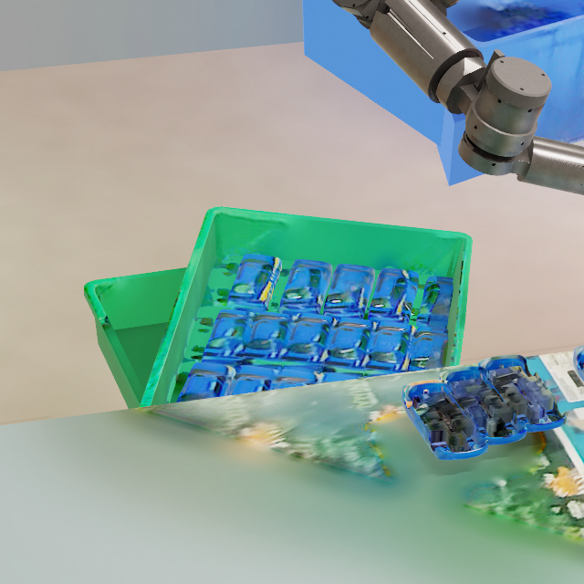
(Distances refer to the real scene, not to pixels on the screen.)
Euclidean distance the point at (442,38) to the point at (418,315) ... 0.7 meters
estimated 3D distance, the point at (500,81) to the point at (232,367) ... 0.7 meters
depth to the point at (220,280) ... 2.9 meters
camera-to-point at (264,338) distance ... 2.7 meters
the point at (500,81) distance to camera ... 2.1 meters
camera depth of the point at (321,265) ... 2.9 meters
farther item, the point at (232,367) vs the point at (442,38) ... the point at (232,367)
